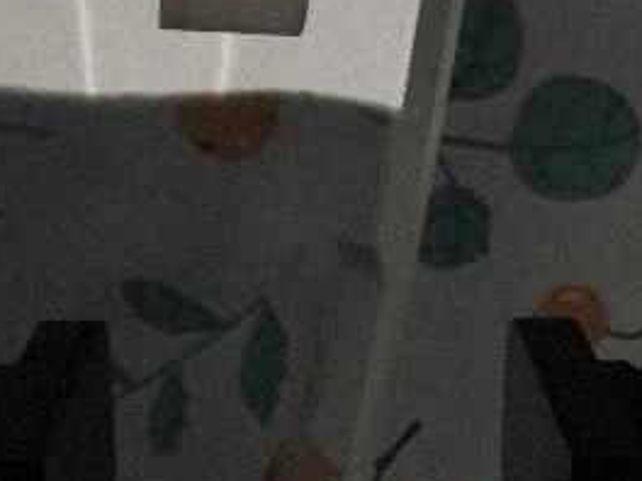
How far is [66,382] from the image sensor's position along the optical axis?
13.7 centimetres

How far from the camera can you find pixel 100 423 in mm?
152

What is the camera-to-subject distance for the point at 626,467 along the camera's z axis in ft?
0.386

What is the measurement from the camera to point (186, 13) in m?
0.276

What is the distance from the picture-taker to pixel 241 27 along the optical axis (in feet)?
0.920

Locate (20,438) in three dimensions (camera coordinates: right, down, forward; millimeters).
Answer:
(-26, 17, 125)

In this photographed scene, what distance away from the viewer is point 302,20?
0.917ft

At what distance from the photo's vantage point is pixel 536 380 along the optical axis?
5.47 inches

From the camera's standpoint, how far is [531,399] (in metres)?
0.142

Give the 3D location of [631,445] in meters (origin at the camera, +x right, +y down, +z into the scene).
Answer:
(0.026, 0.017, 0.124)

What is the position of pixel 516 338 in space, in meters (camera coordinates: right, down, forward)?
(0.020, 0.010, 0.151)

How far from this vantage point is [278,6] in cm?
27.7
